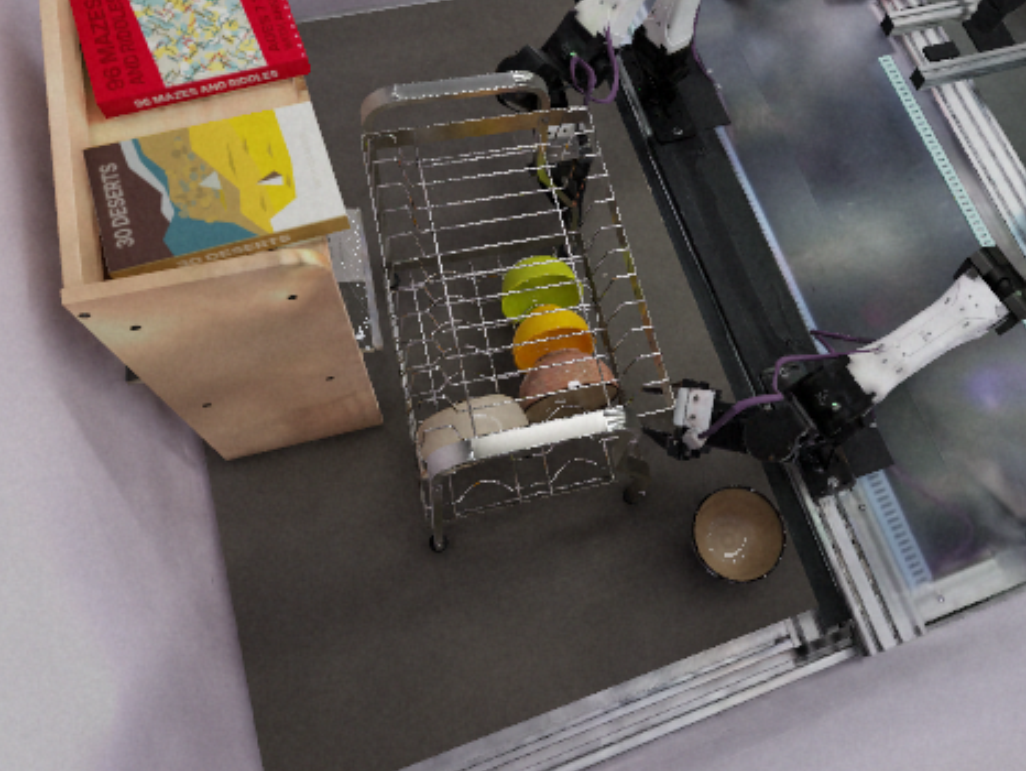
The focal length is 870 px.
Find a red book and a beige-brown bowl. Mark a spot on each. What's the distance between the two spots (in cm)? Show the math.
Red book: pixel (131, 27), depth ≈ 81.8 cm
Beige-brown bowl: pixel (738, 523), depth ≈ 117.7 cm
Gap in the image plane ≈ 82.7 cm
Depth gap = 117.7 − 81.8 = 35.9 cm
Total distance = √(gap in the image plane² + depth gap²) = √(82.7² + 35.9²) = 90.2 cm
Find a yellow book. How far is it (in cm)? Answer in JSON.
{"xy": [192, 175], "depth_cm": 76.9}
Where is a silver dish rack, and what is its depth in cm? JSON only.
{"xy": [481, 84], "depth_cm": 89.7}
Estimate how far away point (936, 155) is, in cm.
148.2
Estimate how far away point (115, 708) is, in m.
0.657
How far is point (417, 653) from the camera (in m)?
1.068
